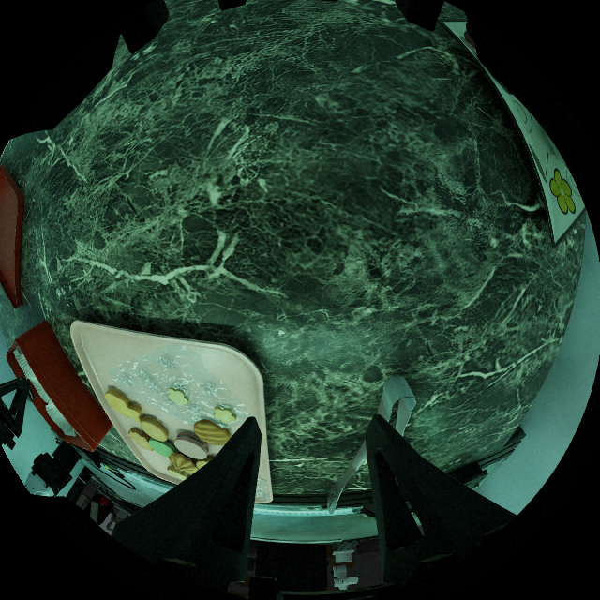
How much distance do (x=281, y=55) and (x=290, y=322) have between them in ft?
0.60

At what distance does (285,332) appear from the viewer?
15.4 centimetres

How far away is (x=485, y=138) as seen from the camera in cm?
9.7

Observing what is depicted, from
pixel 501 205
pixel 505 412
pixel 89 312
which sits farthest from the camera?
pixel 505 412

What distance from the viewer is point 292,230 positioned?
0.13 meters

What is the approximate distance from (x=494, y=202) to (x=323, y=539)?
840mm

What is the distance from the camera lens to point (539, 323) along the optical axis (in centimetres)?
14.7

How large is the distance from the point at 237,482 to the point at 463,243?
18.9 cm

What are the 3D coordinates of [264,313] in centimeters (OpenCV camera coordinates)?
(-2.3, 0.9, 15.0)

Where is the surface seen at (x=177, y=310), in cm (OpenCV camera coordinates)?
(-9.0, 0.8, 15.1)

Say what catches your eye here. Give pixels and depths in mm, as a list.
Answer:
- striped oval cookie (219, 439): 186 mm
- red box (66, 399): 161 mm
- clear wrapper (160, 365): 166 mm
- pink round cookie (193, 448): 195 mm

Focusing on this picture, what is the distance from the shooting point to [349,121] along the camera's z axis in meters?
0.10

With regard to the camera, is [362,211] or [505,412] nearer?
[362,211]

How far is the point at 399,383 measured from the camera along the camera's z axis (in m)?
0.15

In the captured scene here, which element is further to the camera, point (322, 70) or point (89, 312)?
point (89, 312)

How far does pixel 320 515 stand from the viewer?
293 mm

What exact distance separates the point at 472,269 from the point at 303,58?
0.19m

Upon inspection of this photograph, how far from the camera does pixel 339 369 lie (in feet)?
0.54
